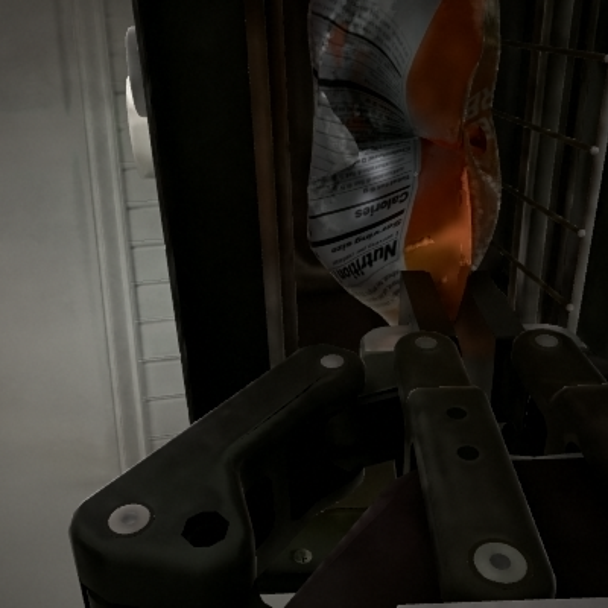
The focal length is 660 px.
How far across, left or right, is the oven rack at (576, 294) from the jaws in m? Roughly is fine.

Maybe 0.05 m right.

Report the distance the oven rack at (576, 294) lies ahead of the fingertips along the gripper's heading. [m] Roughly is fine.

It's 0.03 m.

